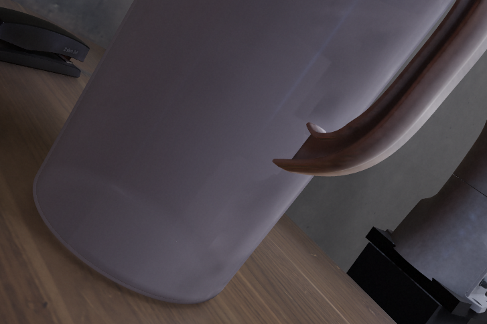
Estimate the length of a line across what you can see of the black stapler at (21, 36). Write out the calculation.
Physical size ≈ 5.1 cm
Opposite edges: (15, 64), (27, 14)
Size in the image = √((27 - 15)² + (64 - 14)²) = 51 px
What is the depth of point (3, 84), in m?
0.48
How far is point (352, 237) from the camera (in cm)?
167.8
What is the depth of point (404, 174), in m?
1.68
